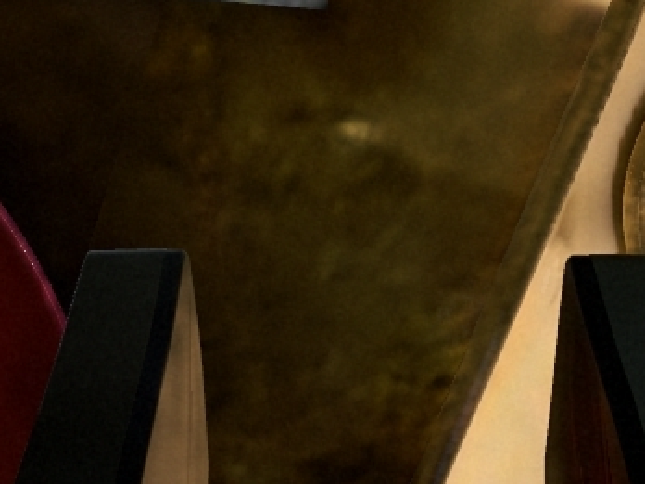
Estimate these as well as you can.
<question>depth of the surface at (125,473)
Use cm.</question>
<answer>6.4</answer>
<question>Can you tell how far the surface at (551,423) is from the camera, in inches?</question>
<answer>3.5</answer>
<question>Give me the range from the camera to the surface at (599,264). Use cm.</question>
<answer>7.8</answer>
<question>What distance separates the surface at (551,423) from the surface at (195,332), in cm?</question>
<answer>2.6</answer>
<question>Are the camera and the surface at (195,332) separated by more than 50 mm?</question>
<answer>Yes.</answer>
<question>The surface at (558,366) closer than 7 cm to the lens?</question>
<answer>No.</answer>
